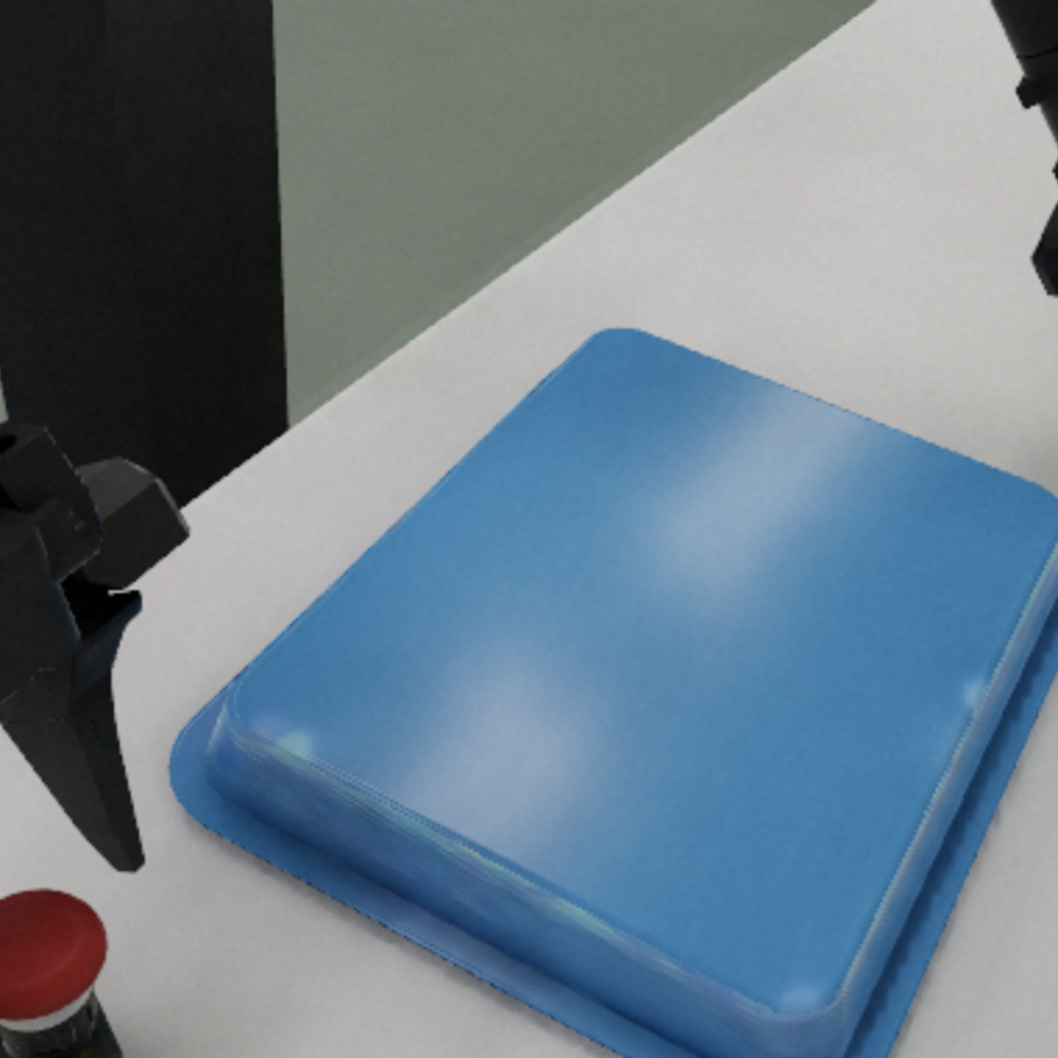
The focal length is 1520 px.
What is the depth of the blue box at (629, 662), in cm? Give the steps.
Actual size ≈ 25.1 cm
Edges: (387, 531), (976, 850)
Size in pixels = √((976 − 387)² + (850 − 531)²) = 670 px
Depth = focal length × actual size ÷ size in pixels = 1520 × 25.1 ÷ 670 = 56.9 cm
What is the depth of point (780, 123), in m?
0.985
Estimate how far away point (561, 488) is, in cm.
62.7
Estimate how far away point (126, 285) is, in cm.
92.9
